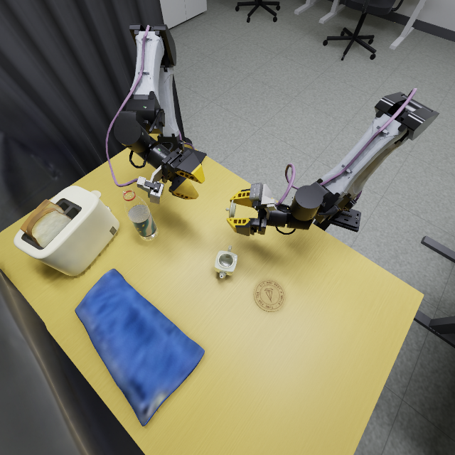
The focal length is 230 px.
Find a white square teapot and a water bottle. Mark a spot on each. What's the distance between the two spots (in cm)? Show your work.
White square teapot: pixel (222, 261), depth ~ 73.8 cm
Water bottle: pixel (144, 229), depth ~ 70.1 cm
Gap across the image ~ 25.8 cm
Depth gap = 73.8 - 70.1 = 3.7 cm
Total distance = sqrt(gap across the image**2 + depth gap**2) = sqrt(25.8**2 + 3.7**2) = 26.1 cm
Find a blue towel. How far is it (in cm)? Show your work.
Location: (148, 369)
Edges: (79, 302), (175, 389)
Size in the image = sqrt((175 - 79)**2 + (389 - 302)**2) = 130 px
Real size ~ 35.3 cm
Distance = focal length * real size / size in the image = 230 * 35.3 / 130 = 62.5 cm
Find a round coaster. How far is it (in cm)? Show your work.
Location: (272, 294)
Edges: (269, 278), (269, 312)
Size in the image = 312 - 278 = 34 px
Real size ~ 9.7 cm
Distance = focal length * real size / size in the image = 230 * 9.7 / 34 = 65.6 cm
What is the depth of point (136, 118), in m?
0.48
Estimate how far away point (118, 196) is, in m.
0.86
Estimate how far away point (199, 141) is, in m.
2.03
